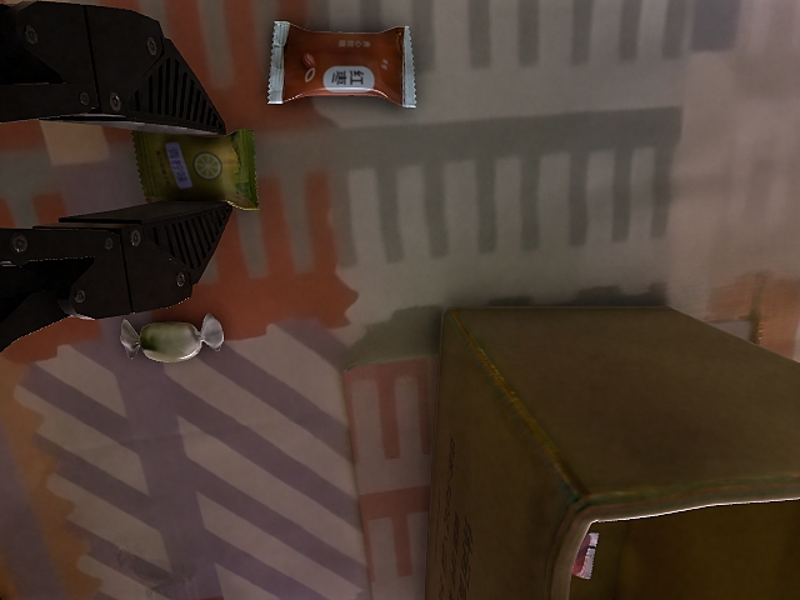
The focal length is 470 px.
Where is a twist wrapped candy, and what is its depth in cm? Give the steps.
Position in the image: (180, 336)
Edges: (121, 342), (223, 336)
Size in pixels = √((223 − 121)² + (342 − 336)²) = 102 px
Real size ≈ 5.0 cm
Distance = focal length × real size / size in pixels = 470 × 5.0 / 102 = 23.0 cm
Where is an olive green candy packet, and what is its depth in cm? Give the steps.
Position in the image: (209, 161)
Edges: (137, 170), (256, 170)
Size in pixels = 256 − 137 = 119 px
Real size ≈ 4.6 cm
Distance = focal length × real size / size in pixels = 470 × 4.6 / 119 = 18.2 cm
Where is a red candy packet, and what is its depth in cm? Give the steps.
Position in the image: (353, 59)
Edges: (270, 62), (413, 66)
Size in pixels = √((413 − 270)² + (66 − 62)²) = 143 px
Real size ≈ 6.4 cm
Distance = focal length × real size / size in pixels = 470 × 6.4 / 143 = 21.0 cm
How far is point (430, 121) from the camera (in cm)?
22.9
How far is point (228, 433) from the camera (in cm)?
26.3
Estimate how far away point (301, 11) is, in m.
0.209
